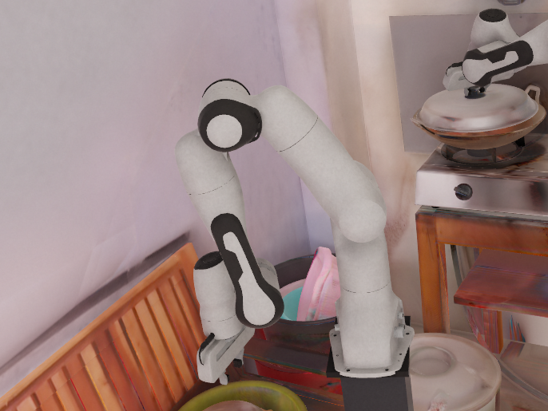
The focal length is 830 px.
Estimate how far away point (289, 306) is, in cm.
249.4
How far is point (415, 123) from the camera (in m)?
2.365
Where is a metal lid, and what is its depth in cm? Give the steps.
Location: (470, 116)
Edges: (416, 114), (536, 102)
Span in pixels = sqrt((536 - 416)**2 + (114 - 102)**2) = 121 px
Actual span ~ 33.9 cm
Distance from the camera = focal length * actual span / span in pixels = 830 * 33.9 / 121 = 232.5 cm
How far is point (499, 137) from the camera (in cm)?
225.8
